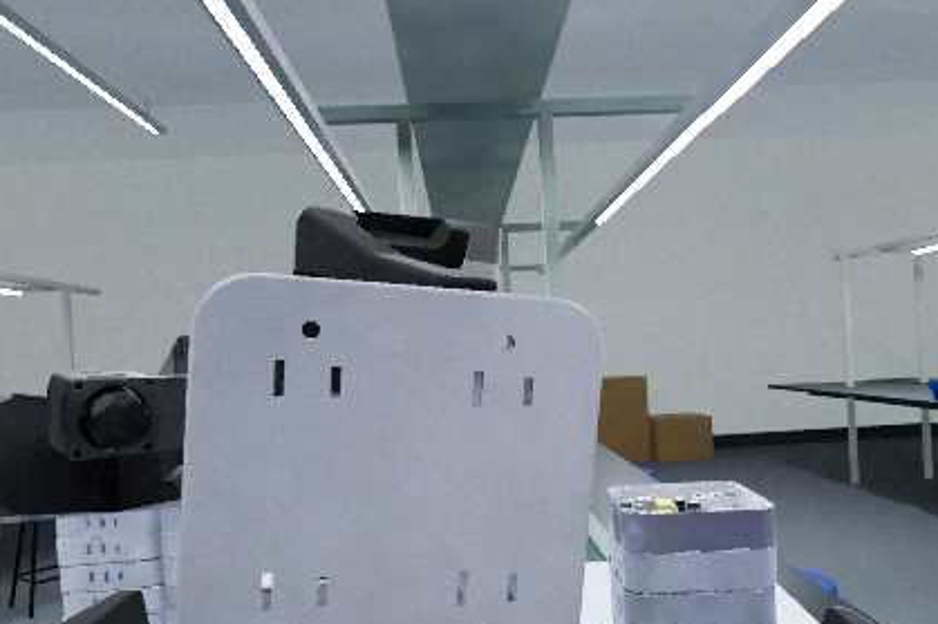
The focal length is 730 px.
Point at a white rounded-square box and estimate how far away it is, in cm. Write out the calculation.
Location: (428, 432)
Endpoints: (183, 476), (590, 510)
Span in the image = √((590 − 183)² + (510 − 476)²) = 408 px
Physical span ≈ 9.3 cm
Distance = focal length × physical span / span in the image = 730 × 9.3 / 408 = 16.6 cm
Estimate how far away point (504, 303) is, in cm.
16.9
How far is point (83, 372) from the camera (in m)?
0.239
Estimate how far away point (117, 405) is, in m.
0.222
